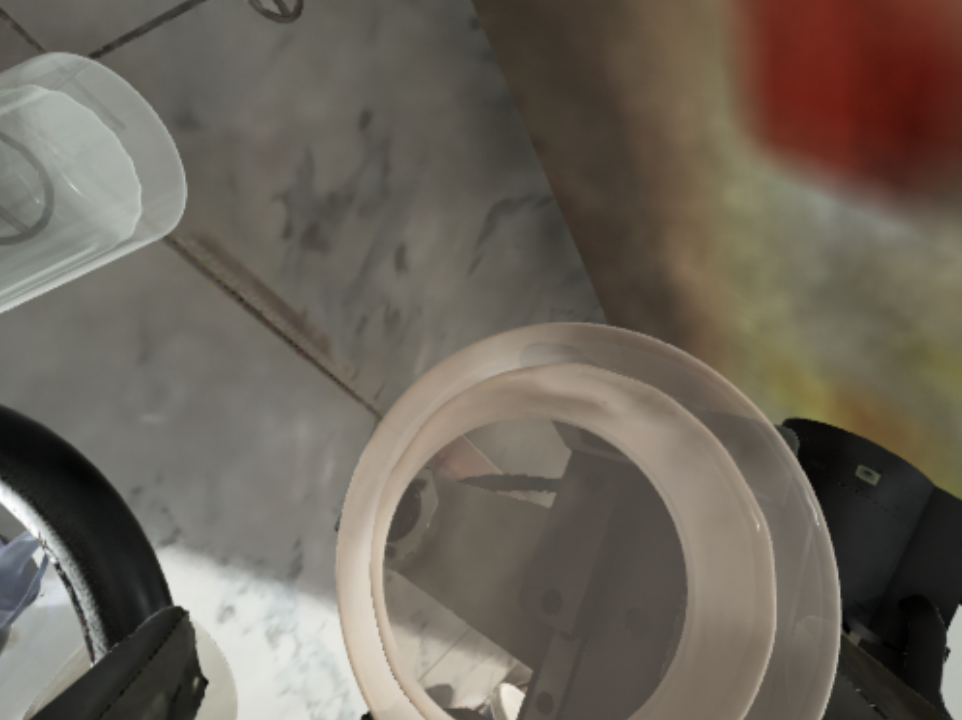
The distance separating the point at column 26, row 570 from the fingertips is 29 cm.
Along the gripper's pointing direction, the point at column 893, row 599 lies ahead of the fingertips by 9 cm.
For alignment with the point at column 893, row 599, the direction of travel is right.
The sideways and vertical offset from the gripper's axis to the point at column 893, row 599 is 14 cm right and 10 cm down.
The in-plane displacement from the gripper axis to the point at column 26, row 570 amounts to 21 cm left and 14 cm down.
